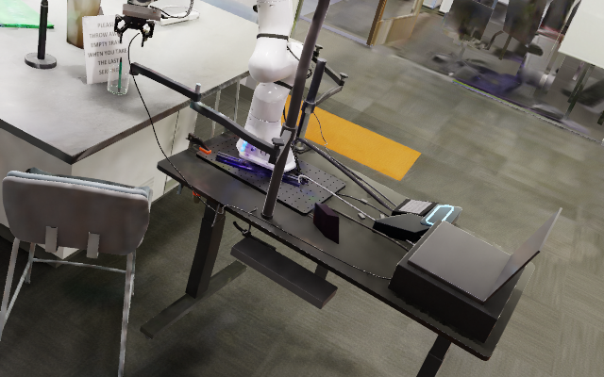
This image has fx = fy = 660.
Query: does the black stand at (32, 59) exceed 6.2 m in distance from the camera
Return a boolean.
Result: false
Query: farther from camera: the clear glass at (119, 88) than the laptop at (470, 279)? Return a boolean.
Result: true
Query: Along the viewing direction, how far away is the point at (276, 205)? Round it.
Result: 2.2 m
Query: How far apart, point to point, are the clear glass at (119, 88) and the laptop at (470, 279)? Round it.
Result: 1.5 m
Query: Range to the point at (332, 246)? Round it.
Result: 2.1 m
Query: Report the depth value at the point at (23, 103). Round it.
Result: 2.3 m
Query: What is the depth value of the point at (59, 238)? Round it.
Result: 2.3 m
